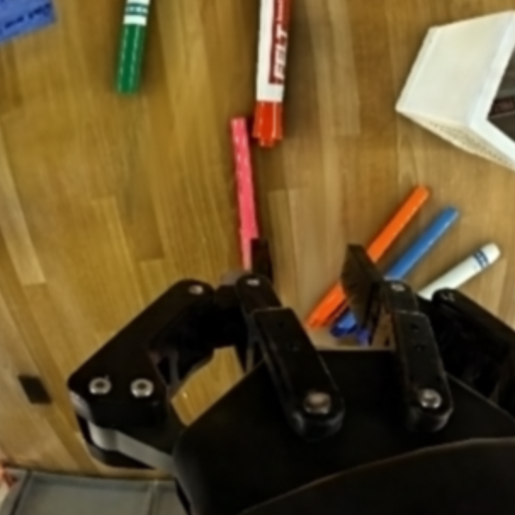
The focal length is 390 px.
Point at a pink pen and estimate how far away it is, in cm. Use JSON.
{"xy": [240, 160], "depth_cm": 24.3}
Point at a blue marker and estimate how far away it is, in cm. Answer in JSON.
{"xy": [425, 242], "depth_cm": 26.8}
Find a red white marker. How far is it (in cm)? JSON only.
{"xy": [271, 53], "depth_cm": 21.0}
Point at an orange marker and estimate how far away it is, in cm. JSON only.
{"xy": [408, 206], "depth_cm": 25.8}
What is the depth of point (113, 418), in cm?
7.7
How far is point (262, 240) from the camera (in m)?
0.164
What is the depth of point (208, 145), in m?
0.249
